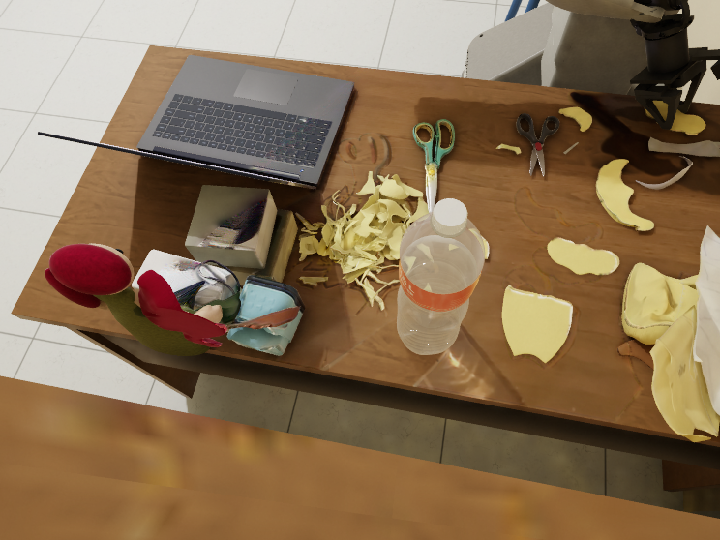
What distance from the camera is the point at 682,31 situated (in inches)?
30.07

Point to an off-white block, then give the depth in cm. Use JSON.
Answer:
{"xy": [243, 214], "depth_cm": 72.2}

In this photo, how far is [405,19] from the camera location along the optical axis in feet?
6.571

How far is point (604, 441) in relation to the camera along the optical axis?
3.101 feet

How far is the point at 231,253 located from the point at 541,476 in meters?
0.996

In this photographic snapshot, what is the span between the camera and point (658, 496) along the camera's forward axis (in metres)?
1.239

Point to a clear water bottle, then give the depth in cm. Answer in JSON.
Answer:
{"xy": [432, 258], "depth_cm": 47.2}

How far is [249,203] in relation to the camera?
729mm

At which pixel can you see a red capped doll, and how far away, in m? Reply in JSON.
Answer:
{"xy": [102, 285], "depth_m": 0.528}

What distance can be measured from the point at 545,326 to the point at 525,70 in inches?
32.80

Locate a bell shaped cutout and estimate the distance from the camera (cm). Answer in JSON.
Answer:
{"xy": [527, 316], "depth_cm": 74.6}

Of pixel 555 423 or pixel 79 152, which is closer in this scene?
pixel 555 423

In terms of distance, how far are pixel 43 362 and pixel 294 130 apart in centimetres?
109.7

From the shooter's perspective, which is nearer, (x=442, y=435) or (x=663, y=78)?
(x=663, y=78)

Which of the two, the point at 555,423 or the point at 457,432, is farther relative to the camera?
the point at 457,432

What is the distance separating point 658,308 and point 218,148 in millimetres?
733

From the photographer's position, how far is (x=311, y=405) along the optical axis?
1.381m

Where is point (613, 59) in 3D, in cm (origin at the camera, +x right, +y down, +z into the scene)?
(50.2, -41.8, 101.6)

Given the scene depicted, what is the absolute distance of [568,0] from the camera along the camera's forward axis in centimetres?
76.2

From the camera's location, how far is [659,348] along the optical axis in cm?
62.4

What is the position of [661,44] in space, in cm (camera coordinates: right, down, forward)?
(45.7, -34.2, 77.6)

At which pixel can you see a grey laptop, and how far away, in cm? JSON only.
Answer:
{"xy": [267, 111], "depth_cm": 92.6}
